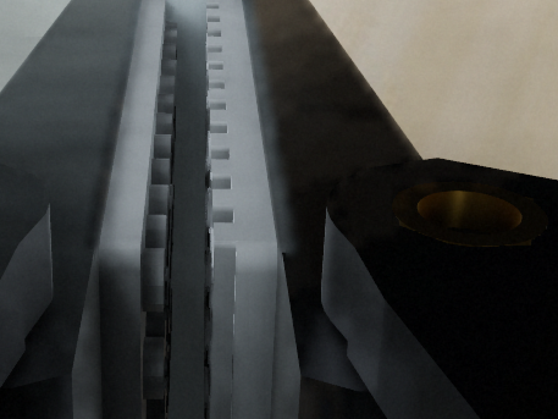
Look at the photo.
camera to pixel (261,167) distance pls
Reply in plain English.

Estimated at 6.2 cm.

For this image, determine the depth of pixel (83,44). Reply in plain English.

Roughly 7.9 cm.

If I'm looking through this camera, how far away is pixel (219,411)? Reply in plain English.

Maybe 5.8 cm.

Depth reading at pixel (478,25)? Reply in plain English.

Estimated at 25.7 cm.

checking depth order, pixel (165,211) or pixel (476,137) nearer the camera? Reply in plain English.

Pixel (165,211) is the nearer one.

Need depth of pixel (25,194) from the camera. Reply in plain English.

Looks like 4.4 cm.

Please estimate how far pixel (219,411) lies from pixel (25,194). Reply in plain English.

The distance is about 1.9 cm.

